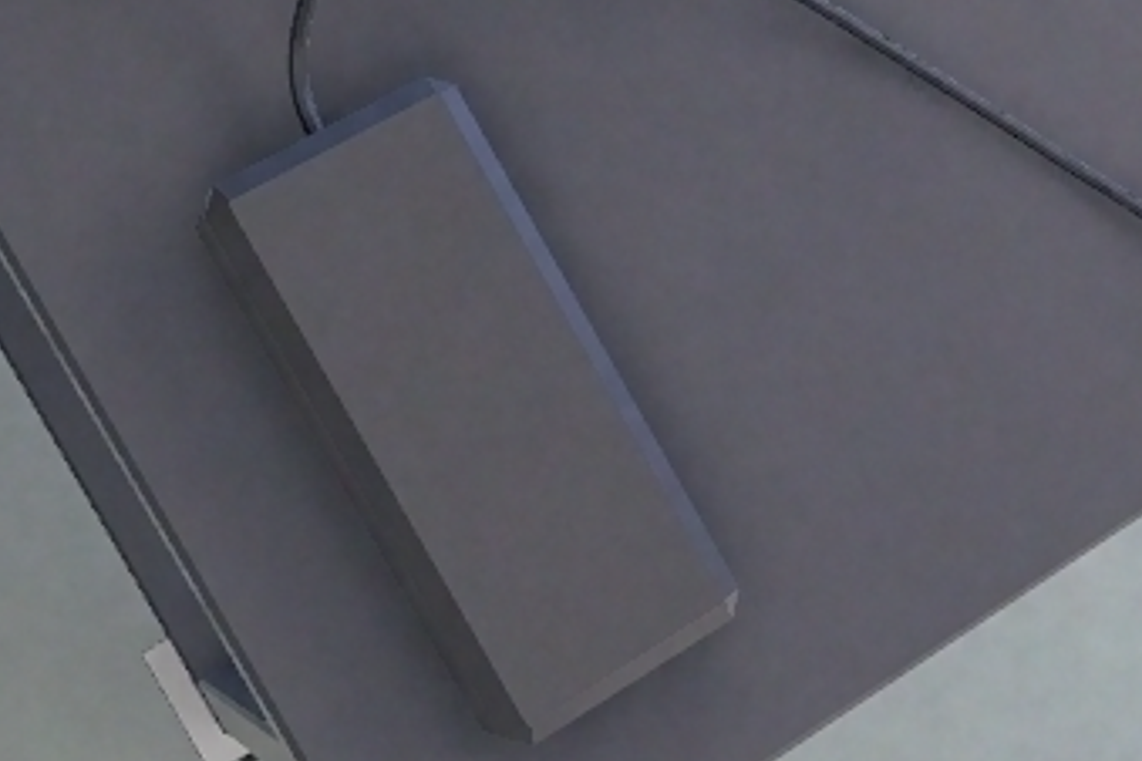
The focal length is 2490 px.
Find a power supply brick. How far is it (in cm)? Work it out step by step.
Position in the image: (466, 341)
Edge pixels: (312, 134), (626, 683)
Size in pixels = sqrt((626 - 312)**2 + (683 - 134)**2) = 632 px
Actual size ~ 13.8 cm
Depth = focal length * actual size / size in pixels = 2490 * 13.8 / 632 = 54.4 cm
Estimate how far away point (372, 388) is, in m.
0.538
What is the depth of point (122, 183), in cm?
56.0
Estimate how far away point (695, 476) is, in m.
0.595
